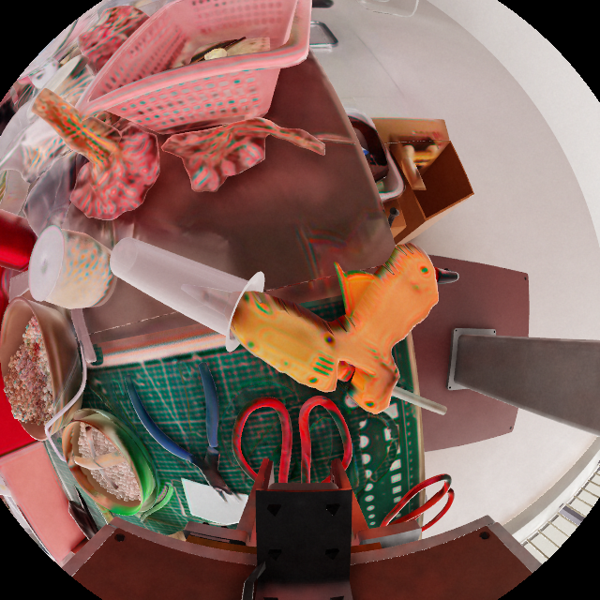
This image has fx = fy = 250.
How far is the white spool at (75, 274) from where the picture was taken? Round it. approx. 5 inches
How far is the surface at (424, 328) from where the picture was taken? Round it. approx. 24 inches
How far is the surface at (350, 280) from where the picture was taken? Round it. approx. 6 inches
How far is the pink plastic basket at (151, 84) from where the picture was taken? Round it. approx. 4 inches
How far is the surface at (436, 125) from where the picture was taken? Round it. approx. 22 inches
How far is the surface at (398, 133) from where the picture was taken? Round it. approx. 22 inches
